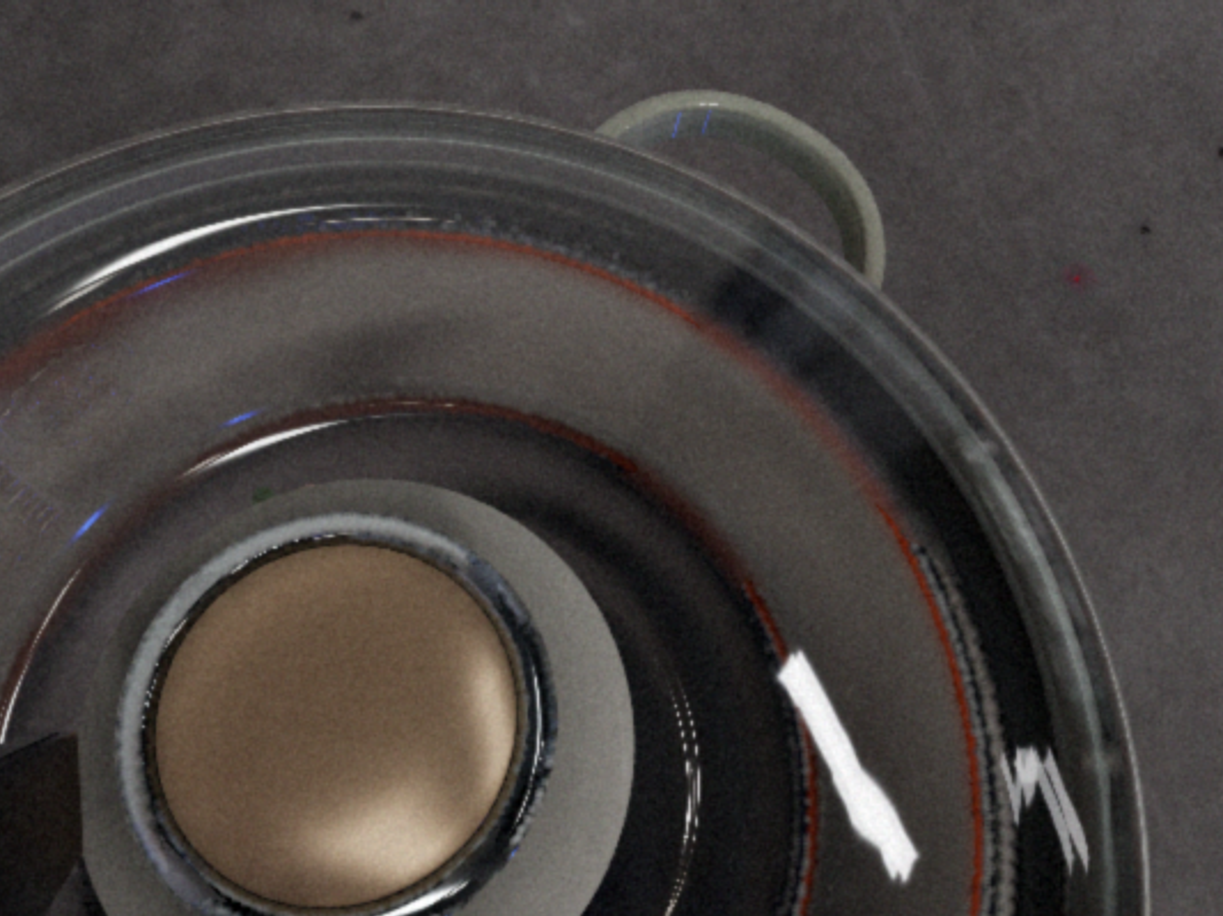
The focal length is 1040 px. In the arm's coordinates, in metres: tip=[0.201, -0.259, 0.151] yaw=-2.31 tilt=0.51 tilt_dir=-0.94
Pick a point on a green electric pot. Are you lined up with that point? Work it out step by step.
Green electric pot: pixel (779, 143)
Going straight down, the gripper lands at: (597, 821)
Gap right in the picture ≈ 0.046 m
Gap up in the picture ≈ 0.139 m
Picture right, in the arm's axes = (cos(yaw), sin(yaw)) = (cos(-2.31), sin(-2.31)) = (-0.674, -0.739)
Picture up, in the arm's axes = (-sin(yaw), cos(yaw)) = (0.739, -0.674)
Move = gap right × picture right + gap up × picture up = 0.046 × (-0.674, -0.739) + 0.139 × (0.739, -0.674) = (0.072, -0.128) m
New position = tip + move = (0.201, -0.259) + (0.072, -0.128) = (0.273, -0.387) m
Length of the move = √(0.072² + (-0.128)²) = 0.147 m
Lined up (within 0.02 m)? 0.147 ≥ 0.02, so no
